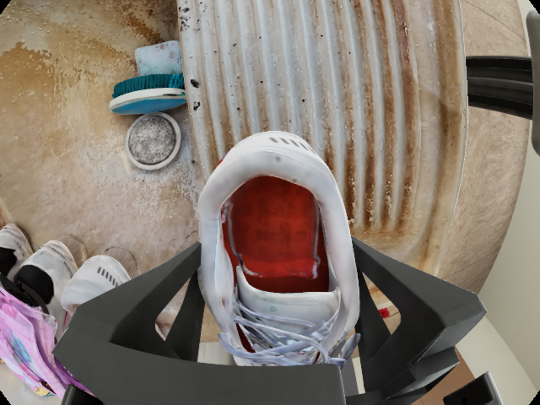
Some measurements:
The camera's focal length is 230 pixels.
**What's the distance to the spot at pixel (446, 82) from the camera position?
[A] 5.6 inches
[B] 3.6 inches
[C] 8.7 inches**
[A]

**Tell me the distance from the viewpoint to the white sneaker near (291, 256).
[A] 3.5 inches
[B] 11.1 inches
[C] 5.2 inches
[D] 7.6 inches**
[C]

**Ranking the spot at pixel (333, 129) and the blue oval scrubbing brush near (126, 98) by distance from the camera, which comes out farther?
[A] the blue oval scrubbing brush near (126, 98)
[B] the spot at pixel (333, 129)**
[A]

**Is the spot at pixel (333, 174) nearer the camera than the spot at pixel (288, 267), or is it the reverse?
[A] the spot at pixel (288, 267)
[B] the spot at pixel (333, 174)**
[A]

